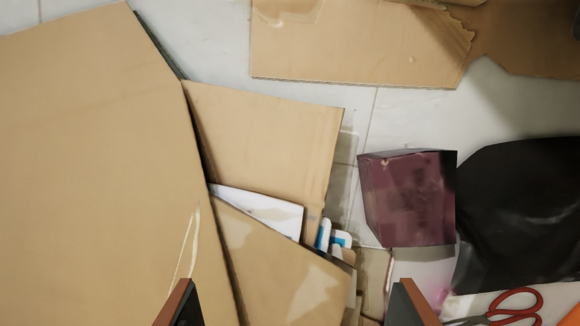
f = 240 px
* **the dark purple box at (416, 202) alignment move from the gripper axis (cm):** right: 17; down: 9
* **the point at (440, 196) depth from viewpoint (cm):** 33
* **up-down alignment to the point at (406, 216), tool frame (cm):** down: 11
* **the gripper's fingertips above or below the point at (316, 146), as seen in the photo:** below
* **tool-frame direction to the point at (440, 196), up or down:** down
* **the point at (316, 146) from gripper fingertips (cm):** 26
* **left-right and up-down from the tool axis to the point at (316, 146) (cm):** right: 3; down: 2
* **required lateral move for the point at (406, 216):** right
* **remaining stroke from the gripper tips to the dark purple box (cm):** 21
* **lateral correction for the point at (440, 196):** right
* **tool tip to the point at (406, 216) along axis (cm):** 21
